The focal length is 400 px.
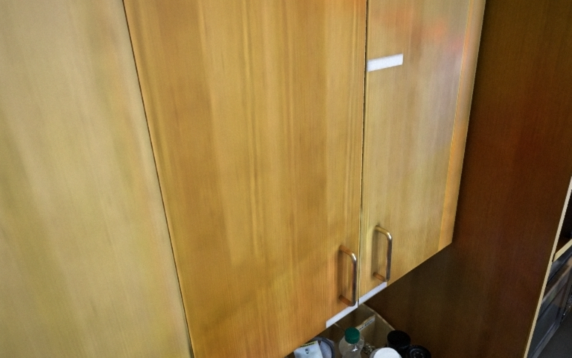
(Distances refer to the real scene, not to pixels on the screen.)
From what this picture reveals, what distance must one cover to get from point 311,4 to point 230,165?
204 millimetres

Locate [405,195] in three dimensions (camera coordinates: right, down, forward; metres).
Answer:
(0.209, 0.028, 0.706)

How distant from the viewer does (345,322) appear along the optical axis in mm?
1221

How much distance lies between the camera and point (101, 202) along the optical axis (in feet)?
1.24

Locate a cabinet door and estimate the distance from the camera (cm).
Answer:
(414, 60), 60.9 cm

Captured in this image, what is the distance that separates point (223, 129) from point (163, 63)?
0.306ft

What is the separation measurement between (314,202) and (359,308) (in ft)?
2.46

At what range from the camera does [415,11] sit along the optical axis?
22.70 inches

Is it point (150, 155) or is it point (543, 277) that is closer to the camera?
point (150, 155)

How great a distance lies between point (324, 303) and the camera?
64.7cm

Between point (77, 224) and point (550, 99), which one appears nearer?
point (77, 224)

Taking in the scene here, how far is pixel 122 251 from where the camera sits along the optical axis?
406 millimetres

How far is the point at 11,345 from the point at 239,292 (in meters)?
0.24

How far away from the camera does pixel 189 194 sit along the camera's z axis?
432 millimetres

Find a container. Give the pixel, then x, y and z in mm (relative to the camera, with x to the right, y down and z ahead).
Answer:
(352, 348), at (168, 427, 1017)

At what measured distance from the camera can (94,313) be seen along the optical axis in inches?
16.04

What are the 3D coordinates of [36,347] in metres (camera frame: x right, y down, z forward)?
(-0.235, 0.158, 0.381)

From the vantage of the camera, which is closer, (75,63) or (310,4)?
(75,63)

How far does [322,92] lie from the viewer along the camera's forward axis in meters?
0.51
